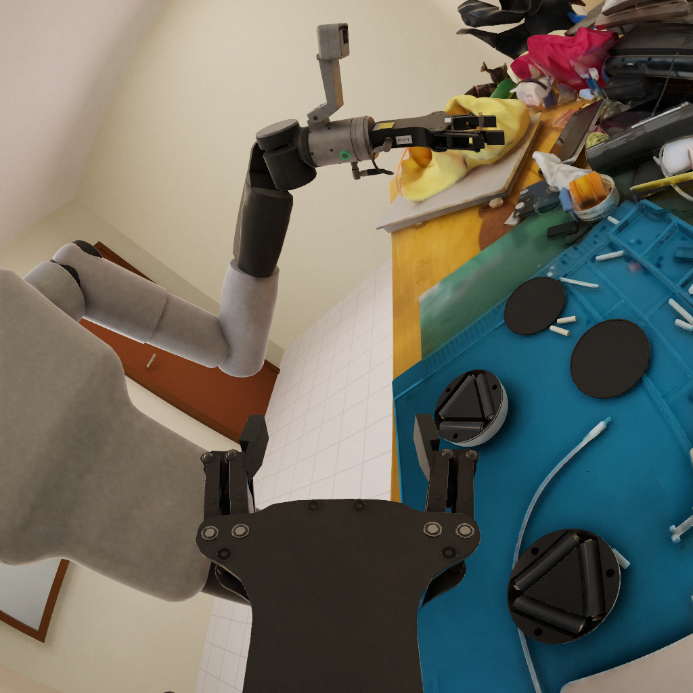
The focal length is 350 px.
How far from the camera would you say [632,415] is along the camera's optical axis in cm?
17.3

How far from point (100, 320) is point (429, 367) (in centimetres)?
43.1

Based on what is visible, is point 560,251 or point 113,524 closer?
point 113,524

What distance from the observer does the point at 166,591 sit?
242 millimetres

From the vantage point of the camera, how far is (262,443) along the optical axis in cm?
15.4

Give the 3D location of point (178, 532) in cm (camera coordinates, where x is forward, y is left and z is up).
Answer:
(27.5, 15.9, -17.5)

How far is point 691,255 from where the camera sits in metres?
0.172

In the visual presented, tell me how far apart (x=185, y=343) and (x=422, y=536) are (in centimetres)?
47.2

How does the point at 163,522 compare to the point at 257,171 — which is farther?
the point at 257,171

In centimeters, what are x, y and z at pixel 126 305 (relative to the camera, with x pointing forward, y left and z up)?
(40.8, 29.5, 5.5)

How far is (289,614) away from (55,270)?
0.453m

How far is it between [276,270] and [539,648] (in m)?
0.523

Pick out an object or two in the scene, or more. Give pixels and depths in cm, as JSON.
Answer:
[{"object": "black round disc", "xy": [605, 344], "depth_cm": 21.3}, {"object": "white cable", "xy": [572, 453], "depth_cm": 19.2}, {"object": "dark grey laptop battery", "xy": [650, 135], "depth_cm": 21.9}]

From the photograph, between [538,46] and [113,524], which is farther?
[538,46]

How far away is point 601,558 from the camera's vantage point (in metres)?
0.124

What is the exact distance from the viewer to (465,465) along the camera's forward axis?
0.420 feet

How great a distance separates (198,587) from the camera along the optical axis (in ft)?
0.871

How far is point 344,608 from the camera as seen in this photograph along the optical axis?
7.5cm
